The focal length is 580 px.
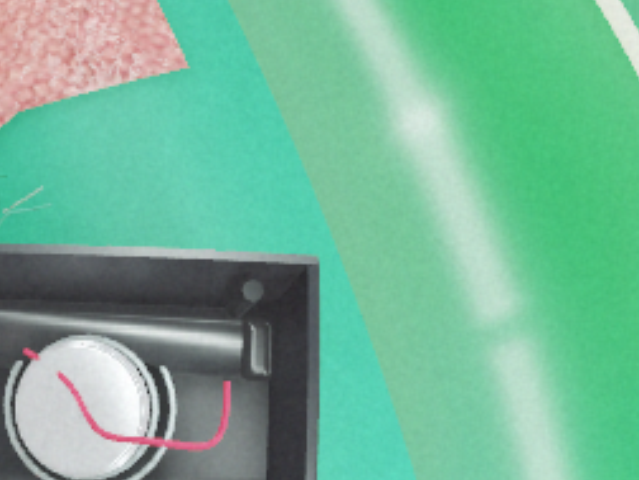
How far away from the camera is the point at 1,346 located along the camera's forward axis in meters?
0.171

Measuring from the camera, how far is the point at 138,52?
0.365 metres

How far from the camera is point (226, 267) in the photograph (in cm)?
16.9

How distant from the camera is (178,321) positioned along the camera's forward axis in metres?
0.191

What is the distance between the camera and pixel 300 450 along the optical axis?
0.528 feet

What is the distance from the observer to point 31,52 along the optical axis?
0.344m

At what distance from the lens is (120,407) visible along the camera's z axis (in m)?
0.159
